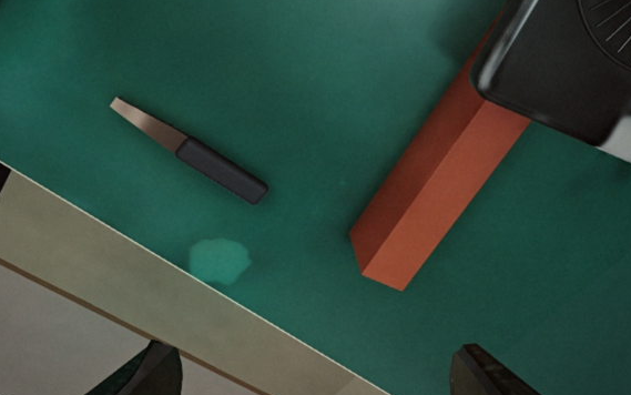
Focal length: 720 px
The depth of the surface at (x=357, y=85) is 34.0cm.
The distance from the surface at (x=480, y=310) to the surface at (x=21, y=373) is 117.5cm.
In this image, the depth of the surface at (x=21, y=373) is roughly 136.2cm.
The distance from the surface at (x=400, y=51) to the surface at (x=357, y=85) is 2.6cm.
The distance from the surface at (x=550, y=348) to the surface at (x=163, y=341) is 102.8cm.
